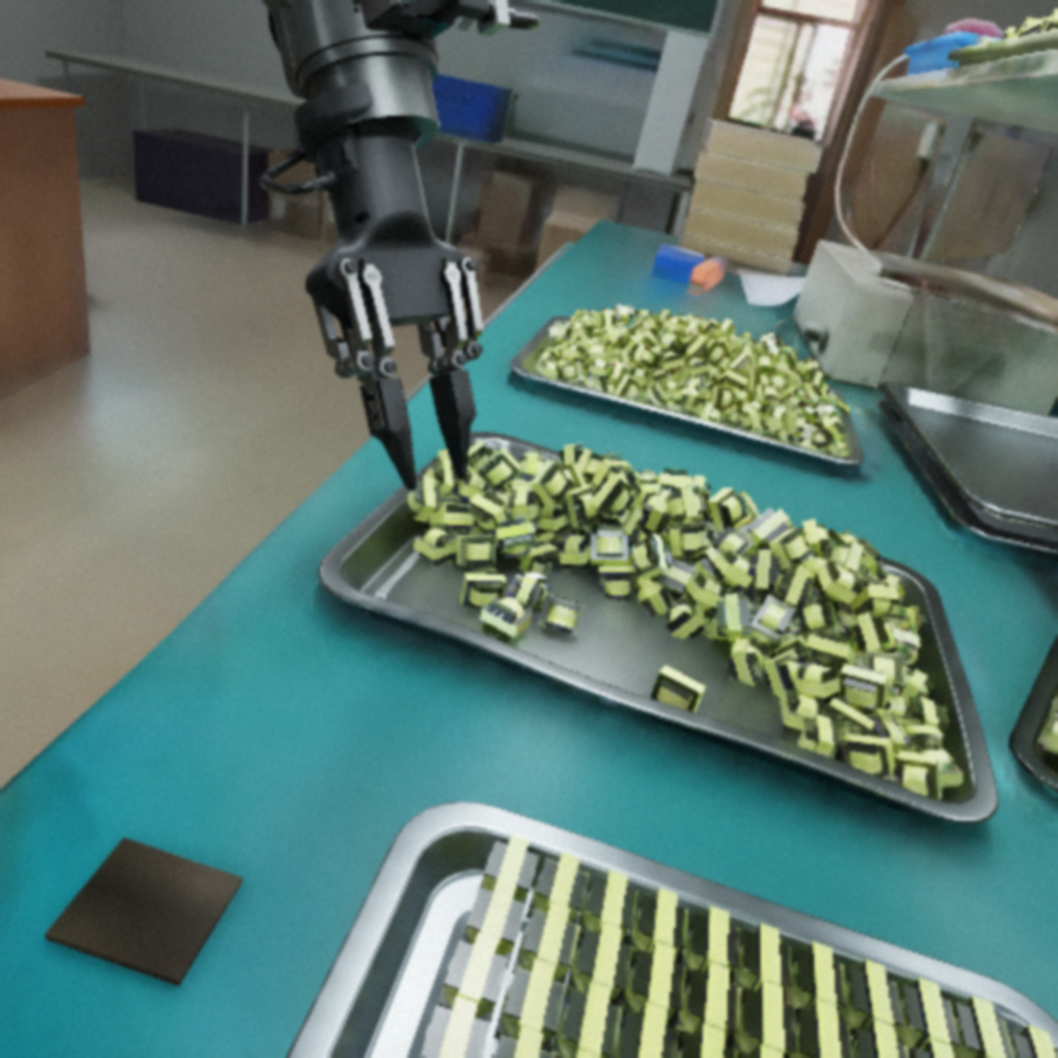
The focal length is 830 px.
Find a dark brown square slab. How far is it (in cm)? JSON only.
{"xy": [153, 893], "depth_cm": 30.7}
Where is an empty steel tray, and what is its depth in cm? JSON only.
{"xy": [1001, 478], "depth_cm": 85.9}
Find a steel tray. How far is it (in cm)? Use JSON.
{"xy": [581, 391], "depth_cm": 85.6}
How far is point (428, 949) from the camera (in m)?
0.316
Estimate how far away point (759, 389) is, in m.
0.891
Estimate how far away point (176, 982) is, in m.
0.283
